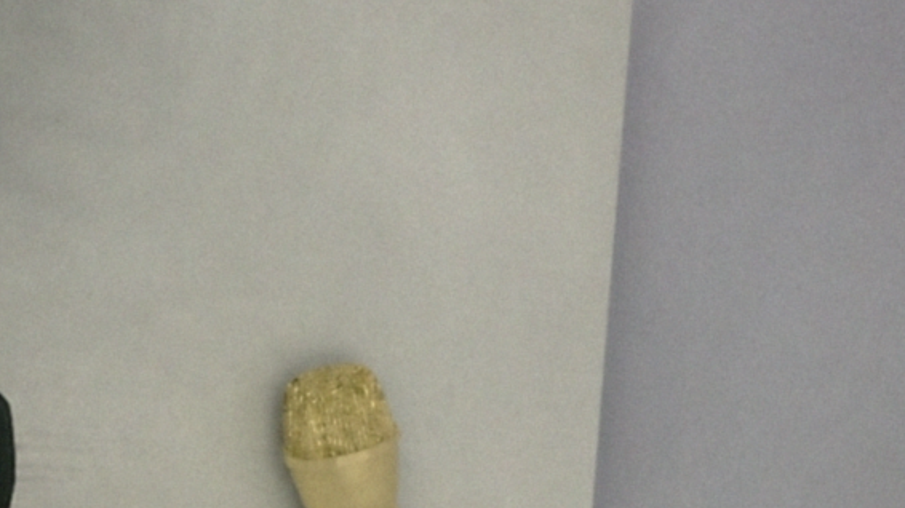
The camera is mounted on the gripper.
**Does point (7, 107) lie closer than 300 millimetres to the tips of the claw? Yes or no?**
no

